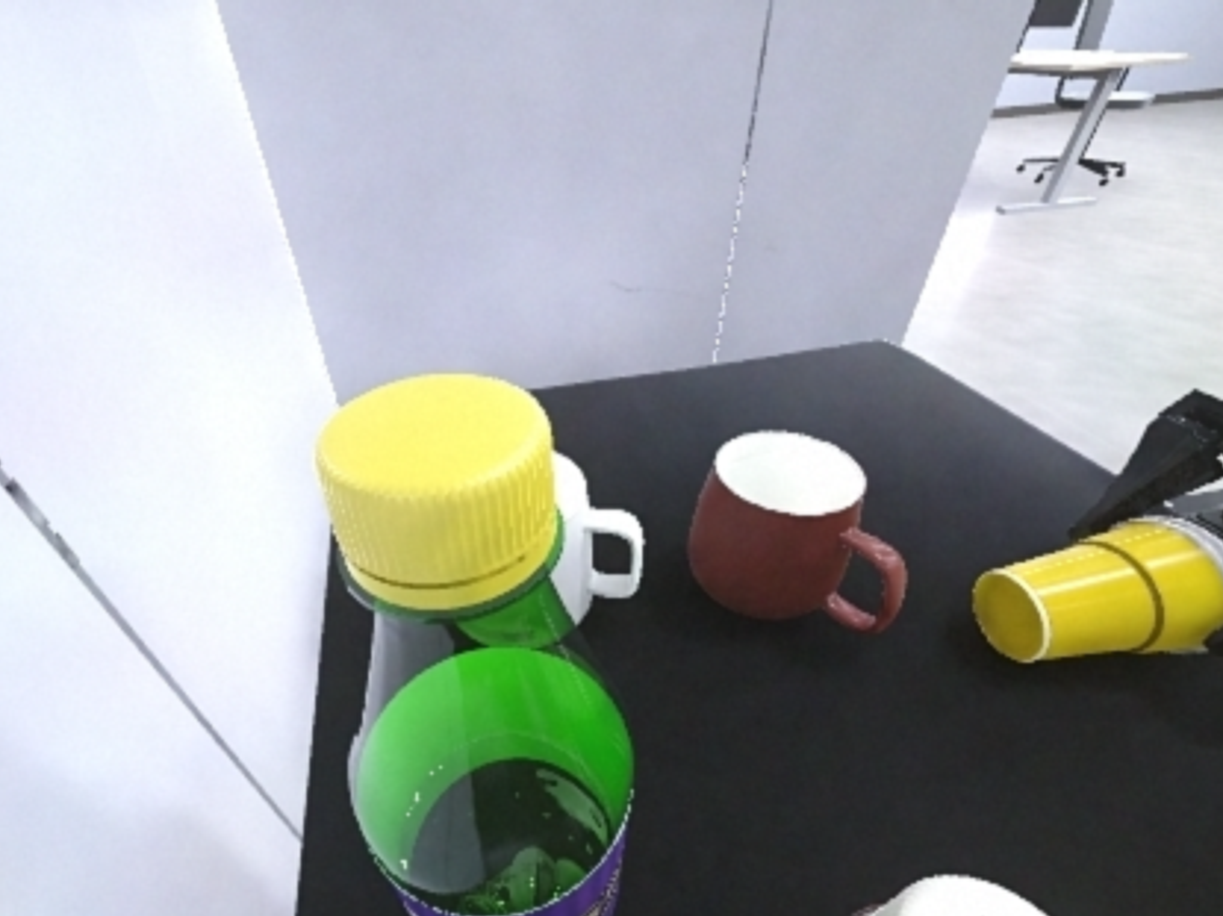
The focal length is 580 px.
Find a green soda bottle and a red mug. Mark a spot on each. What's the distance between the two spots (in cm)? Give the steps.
Green soda bottle: pixel (449, 796), depth ≈ 9.3 cm
Red mug: pixel (744, 531), depth ≈ 31.1 cm
Gap across the image ≈ 13.3 cm
Depth gap = 31.1 − 9.3 = 21.8 cm
Straight-line distance = √(gap across the image² + depth gap²) = √(13.3² + 21.8²) = 25.5 cm
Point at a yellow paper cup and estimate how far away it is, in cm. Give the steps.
Position in the image: (1165, 611)
Edges: (1102, 533), (1109, 650)
Size in the image = √((1109 − 1102)² + (650 − 533)²) = 117 px
True size ≈ 6.2 cm
Distance = focal length × true size ÷ size in the image = 580 × 6.2 ÷ 117 = 30.7 cm
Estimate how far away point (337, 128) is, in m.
0.434
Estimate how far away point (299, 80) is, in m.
0.412
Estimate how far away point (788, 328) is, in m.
0.647
